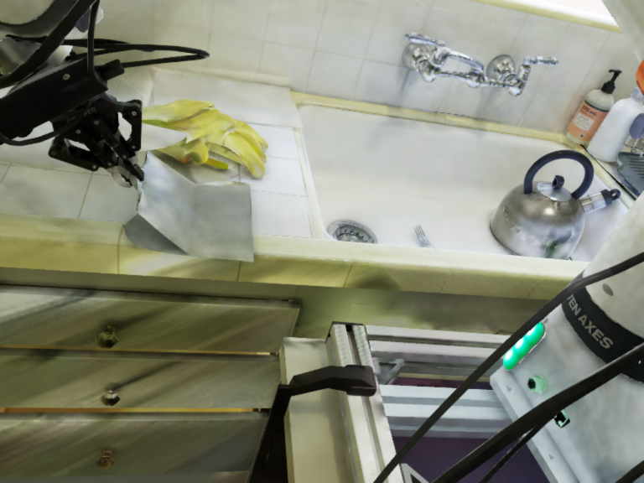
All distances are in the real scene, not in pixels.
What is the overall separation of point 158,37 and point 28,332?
2.043ft

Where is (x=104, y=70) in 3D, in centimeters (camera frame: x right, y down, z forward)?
(-21.7, -17.0, 53.7)

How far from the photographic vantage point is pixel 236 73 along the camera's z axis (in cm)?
114.2

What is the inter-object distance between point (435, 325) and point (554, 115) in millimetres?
727

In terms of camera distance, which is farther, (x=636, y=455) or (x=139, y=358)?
(x=139, y=358)

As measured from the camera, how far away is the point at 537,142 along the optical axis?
134.4cm

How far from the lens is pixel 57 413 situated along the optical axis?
900 mm

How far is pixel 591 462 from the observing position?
489 millimetres

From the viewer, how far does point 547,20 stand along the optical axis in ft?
3.83

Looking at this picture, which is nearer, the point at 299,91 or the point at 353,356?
the point at 353,356

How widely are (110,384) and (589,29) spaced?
121.5 cm

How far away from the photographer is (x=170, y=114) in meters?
0.88

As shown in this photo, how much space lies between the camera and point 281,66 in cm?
114.7

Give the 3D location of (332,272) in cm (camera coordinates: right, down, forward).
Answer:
(1.5, 4.4, 77.3)

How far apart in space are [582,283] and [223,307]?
1.740 feet

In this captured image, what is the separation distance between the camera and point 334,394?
23.02 inches

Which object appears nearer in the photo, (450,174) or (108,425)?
(108,425)

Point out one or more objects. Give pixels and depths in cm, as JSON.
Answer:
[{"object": "yellow rubber gloves", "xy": [205, 137], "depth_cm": 88.8}, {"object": "faucet lever", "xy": [437, 45], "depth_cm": 106.9}, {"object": "silver kettle", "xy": [524, 232], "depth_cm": 116.7}, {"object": "gray cloth", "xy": [226, 220], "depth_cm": 75.3}]
